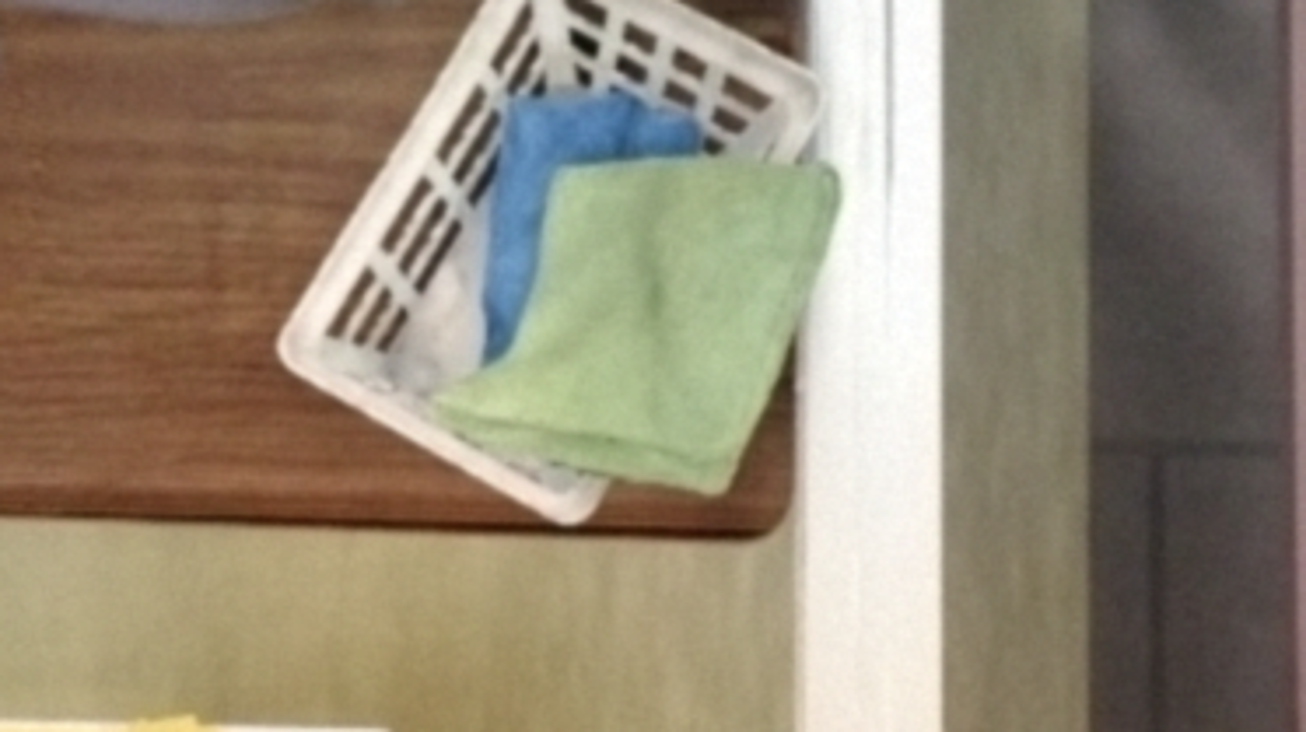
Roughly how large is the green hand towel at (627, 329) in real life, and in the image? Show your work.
Actual span ≈ 9.9 cm
Opposite edges: (572, 469), (697, 157)
Apparent span = √((697 − 572)² + (469 − 157)²) = 336 px
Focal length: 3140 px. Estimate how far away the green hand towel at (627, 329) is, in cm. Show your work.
Distance from the camera = focal length × actual span / apparent span = 3140 × 9.9 / 336 = 92.5 cm
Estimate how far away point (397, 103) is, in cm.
95.4
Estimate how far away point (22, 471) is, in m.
0.939
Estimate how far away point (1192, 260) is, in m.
1.820
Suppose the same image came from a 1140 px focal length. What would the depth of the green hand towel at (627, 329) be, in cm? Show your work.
Distance from the camera = focal length × actual span / apparent span = 1140 × 9.9 / 336 = 33.6 cm
